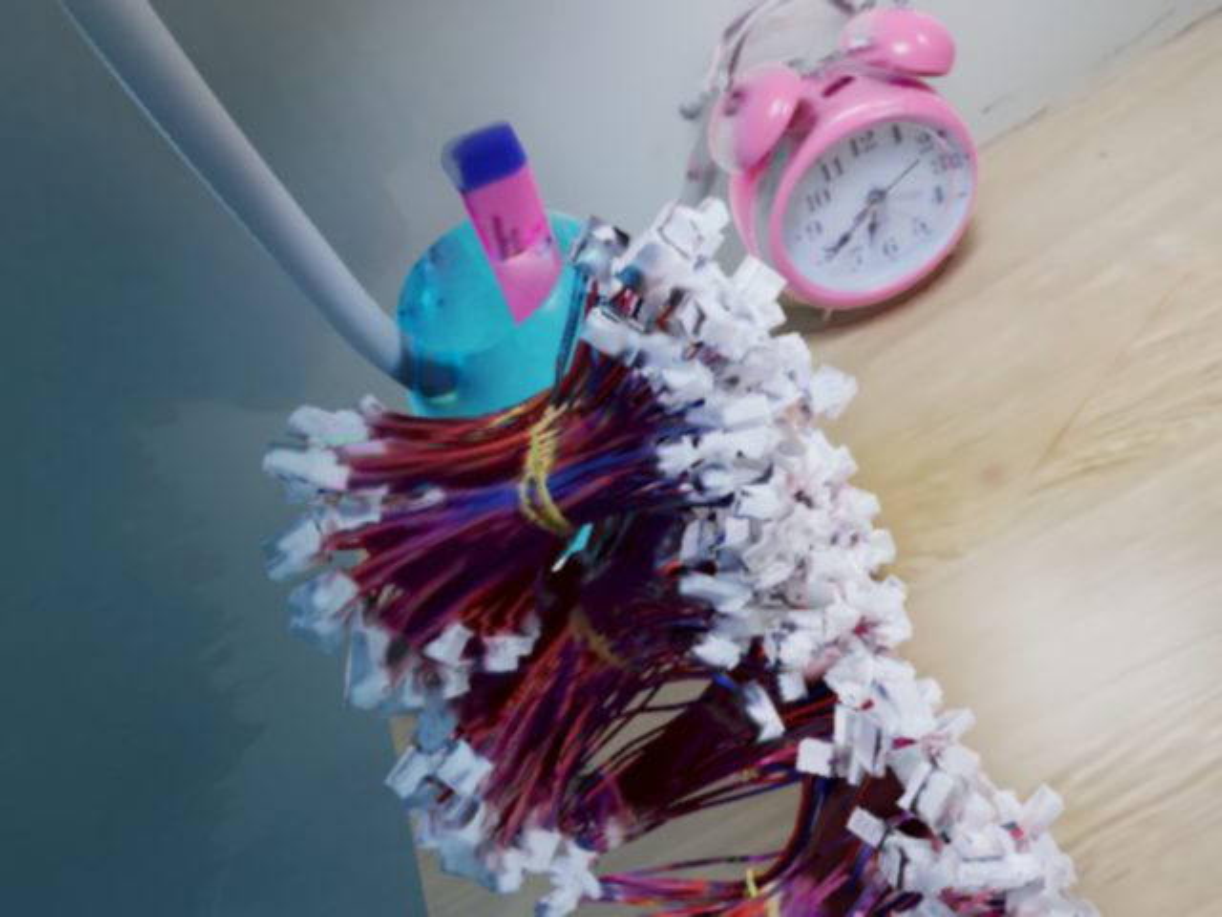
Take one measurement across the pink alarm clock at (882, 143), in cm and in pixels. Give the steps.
Physical size ≈ 8.2 cm
Endpoints: (731, 173), (965, 128)
Size in the image = sqrt((965 - 731)^2 + (173 - 128)^2) = 238 px
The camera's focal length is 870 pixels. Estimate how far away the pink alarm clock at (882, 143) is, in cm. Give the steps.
Depth = focal length * physical size / size in the image = 870 * 8.2 / 238 = 30.0 cm
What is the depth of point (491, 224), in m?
0.265
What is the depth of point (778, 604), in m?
0.211
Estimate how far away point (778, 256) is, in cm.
32.2
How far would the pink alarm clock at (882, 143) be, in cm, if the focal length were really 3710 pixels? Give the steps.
Depth = focal length * physical size / size in the image = 3710 * 8.2 / 238 = 127.8 cm
